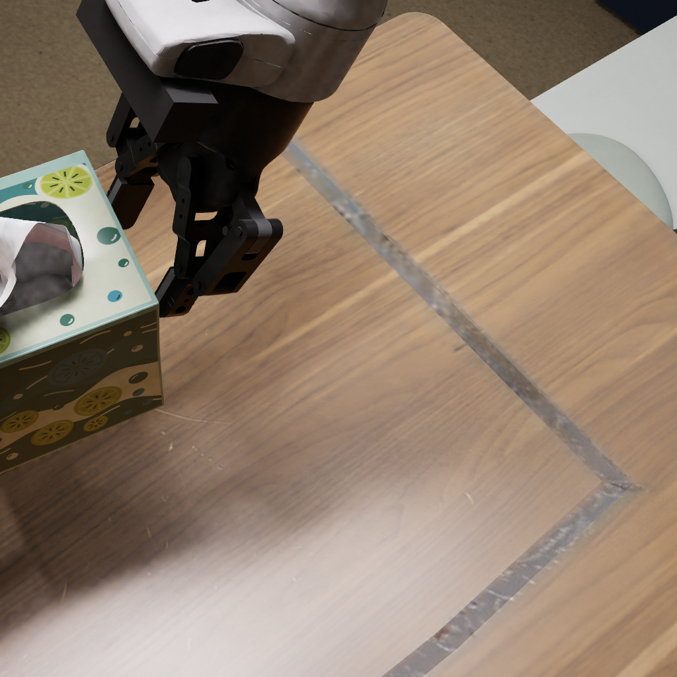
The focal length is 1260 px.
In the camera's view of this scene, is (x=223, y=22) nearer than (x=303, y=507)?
Yes

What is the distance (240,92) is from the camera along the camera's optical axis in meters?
0.616

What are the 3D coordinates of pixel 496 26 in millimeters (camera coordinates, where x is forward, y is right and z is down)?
(2478, 311, -613)

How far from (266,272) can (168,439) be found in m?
0.167

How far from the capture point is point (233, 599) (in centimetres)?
83.8

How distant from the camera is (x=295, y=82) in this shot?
60.6 cm

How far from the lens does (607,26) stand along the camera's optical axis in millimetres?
2522

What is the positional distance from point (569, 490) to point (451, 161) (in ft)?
1.034

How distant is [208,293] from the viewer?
0.679 m

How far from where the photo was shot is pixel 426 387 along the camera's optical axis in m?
0.950

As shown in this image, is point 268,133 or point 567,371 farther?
point 567,371

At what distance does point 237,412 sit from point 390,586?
0.168 m

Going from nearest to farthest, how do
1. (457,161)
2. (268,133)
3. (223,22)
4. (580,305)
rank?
(223,22) < (268,133) < (580,305) < (457,161)

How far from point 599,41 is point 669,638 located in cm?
183.3

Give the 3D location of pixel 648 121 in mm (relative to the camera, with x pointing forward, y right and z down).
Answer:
(1941, 477, -334)

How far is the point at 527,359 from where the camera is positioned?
97.7 centimetres

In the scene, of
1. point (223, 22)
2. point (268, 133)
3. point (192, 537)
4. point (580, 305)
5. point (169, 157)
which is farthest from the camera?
point (580, 305)

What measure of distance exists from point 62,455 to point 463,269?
1.153 feet

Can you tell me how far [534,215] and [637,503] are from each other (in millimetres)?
268

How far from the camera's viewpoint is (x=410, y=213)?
104.0 centimetres

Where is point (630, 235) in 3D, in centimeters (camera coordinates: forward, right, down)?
(106.2, 24.6, -8.7)

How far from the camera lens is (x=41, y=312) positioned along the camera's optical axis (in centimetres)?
66.3

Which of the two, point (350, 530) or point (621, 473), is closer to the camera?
point (350, 530)
